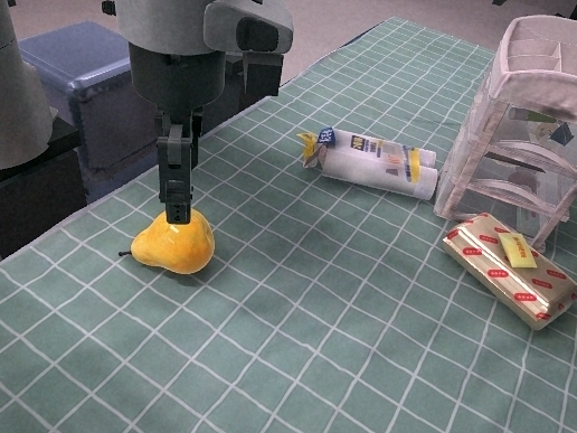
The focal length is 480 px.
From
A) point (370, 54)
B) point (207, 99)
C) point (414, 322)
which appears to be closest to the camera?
point (207, 99)

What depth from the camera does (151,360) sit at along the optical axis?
0.46 meters

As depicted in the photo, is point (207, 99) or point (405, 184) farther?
point (405, 184)

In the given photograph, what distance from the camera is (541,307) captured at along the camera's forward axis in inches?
20.57

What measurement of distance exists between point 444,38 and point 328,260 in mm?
861

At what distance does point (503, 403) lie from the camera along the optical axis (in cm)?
47.5

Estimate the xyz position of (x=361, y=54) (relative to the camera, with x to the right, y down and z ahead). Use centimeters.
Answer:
(16.2, -35.8, 105.5)

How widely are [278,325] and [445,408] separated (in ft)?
0.61

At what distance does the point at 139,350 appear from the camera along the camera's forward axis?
0.46 m

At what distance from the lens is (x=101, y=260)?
1.759 ft

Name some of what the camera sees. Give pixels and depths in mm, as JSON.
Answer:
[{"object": "yellow pear", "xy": [188, 239], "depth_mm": 495}, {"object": "gold snack package", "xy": [548, 301], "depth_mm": 522}]

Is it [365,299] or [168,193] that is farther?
[365,299]

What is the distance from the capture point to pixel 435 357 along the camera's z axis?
0.50 meters

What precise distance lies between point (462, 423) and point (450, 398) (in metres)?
0.03

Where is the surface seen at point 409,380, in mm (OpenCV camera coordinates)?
(123, 167, 480)

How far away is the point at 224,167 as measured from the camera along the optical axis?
69.3 cm

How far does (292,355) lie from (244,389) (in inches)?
2.40

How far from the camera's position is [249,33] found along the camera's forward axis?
13.60 inches
